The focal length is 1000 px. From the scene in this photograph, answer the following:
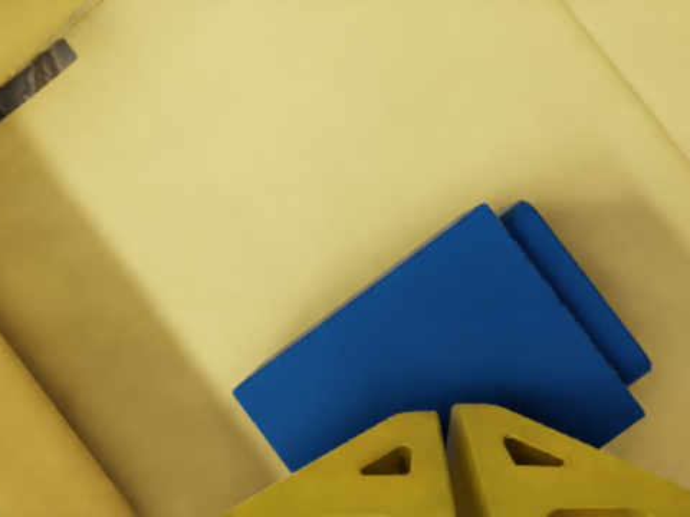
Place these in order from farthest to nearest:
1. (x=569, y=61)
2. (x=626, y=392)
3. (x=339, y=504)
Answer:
(x=569, y=61) → (x=626, y=392) → (x=339, y=504)

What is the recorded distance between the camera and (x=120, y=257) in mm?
153

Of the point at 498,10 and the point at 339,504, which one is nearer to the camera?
the point at 339,504

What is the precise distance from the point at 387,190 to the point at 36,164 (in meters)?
0.054

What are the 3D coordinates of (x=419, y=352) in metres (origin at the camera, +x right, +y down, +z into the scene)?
(0.009, 0.011, 0.120)

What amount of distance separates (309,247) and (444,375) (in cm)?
4.0

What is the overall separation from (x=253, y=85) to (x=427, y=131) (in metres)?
0.027

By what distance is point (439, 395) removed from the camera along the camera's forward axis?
12.0cm

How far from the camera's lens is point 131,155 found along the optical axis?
0.502ft

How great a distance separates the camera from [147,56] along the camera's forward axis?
0.502 ft

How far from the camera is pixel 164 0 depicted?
153 millimetres

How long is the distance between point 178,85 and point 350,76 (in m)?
0.026

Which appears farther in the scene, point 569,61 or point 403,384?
point 569,61

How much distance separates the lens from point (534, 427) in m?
0.105

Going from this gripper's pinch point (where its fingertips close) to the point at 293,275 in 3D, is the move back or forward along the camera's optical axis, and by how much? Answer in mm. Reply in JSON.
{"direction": "forward", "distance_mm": 36}

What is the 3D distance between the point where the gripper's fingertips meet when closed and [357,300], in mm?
19

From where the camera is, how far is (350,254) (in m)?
0.152

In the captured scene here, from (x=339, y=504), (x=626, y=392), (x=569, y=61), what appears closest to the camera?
(x=339, y=504)

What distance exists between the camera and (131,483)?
6.04 inches

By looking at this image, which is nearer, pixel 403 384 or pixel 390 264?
pixel 403 384

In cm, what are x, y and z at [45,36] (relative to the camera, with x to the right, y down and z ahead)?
(-4.5, -3.3, 14.9)

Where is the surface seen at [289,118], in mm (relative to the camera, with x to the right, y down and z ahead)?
(-8, -21, 152)

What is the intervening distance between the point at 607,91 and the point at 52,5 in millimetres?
82

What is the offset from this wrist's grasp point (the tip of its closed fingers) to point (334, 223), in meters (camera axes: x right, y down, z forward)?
(-0.013, -0.026, 0.036)

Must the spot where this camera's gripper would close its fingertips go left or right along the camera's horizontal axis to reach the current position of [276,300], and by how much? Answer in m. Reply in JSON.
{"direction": "left", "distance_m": 0.022}

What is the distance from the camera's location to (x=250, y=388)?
0.120 meters
